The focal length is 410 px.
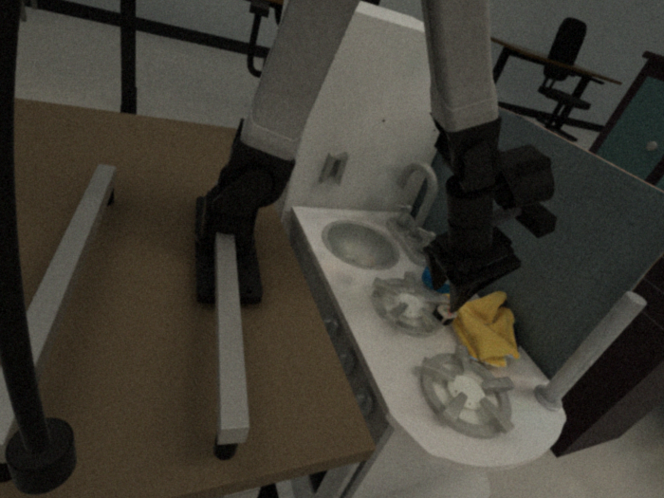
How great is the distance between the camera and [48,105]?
0.71 meters

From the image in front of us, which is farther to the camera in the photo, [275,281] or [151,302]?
[275,281]

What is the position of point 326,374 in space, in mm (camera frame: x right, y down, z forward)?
(-5, 125, 413)

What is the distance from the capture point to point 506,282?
0.72m

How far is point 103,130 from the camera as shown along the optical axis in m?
0.69

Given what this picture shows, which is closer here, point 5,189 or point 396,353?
point 5,189

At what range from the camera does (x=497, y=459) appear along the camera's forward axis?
19.68 inches

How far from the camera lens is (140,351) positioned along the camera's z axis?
0.38 metres

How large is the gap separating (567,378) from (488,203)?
28.2 centimetres

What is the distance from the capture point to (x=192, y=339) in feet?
1.33

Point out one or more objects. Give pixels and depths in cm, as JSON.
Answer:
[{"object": "sink bowl", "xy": [377, 253], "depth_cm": 86.3}, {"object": "yellow cloth", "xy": [477, 324], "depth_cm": 64.9}, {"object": "spout", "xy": [424, 165], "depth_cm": 79.6}]

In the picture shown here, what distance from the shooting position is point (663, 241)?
19.64 inches

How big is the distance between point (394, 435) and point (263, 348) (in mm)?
237

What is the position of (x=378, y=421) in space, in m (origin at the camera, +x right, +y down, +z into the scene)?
(0.064, 0.233, 0.557)

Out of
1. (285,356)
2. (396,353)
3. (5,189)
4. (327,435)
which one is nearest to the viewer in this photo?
(5,189)

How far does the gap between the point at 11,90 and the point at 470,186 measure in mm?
410

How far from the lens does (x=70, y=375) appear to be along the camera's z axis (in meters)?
0.34

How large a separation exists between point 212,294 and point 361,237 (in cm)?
48.6
